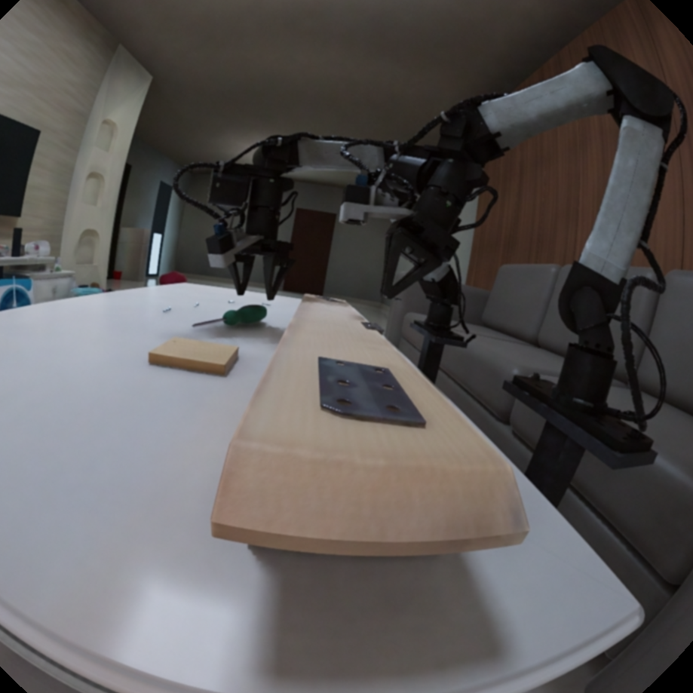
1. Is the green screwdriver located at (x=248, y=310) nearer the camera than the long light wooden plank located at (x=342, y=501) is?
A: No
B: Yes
A: No
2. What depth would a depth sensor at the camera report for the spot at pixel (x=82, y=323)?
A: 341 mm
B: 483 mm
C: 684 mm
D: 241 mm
A: 341 mm
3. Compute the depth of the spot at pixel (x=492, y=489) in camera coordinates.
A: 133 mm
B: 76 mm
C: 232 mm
B: 76 mm
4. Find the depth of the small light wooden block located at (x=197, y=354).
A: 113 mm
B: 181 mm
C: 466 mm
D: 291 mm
D: 291 mm
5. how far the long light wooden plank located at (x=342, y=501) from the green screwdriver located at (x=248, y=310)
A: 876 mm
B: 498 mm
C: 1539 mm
B: 498 mm
